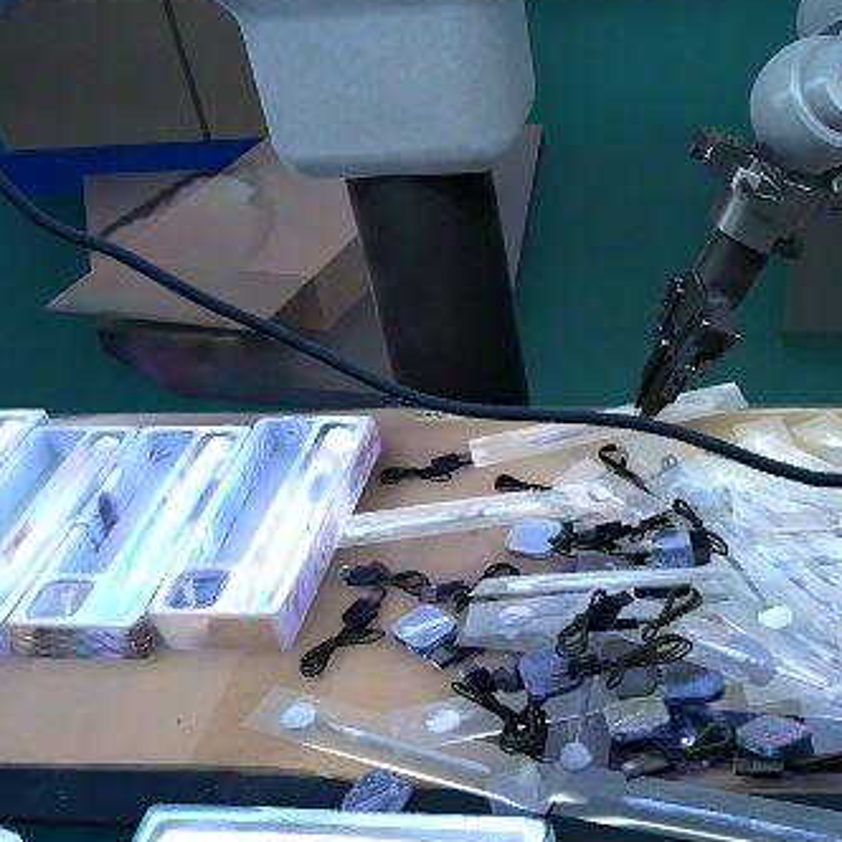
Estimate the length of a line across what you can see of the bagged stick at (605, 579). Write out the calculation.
True size: about 16.9 cm
Edges: (477, 586), (710, 574)
Size in pixels = sqrt((710 - 477)^2 + (586 - 574)^2) = 233 px
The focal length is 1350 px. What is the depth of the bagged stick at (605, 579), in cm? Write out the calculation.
Distance from the camera = focal length * true size / size in pixels = 1350 * 16.9 / 233 = 97.9 cm
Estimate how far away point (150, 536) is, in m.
1.07
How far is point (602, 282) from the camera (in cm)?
304.7
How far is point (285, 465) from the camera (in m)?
1.18
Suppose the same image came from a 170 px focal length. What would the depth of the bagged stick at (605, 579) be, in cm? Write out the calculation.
Distance from the camera = focal length * true size / size in pixels = 170 * 16.9 / 233 = 12.3 cm
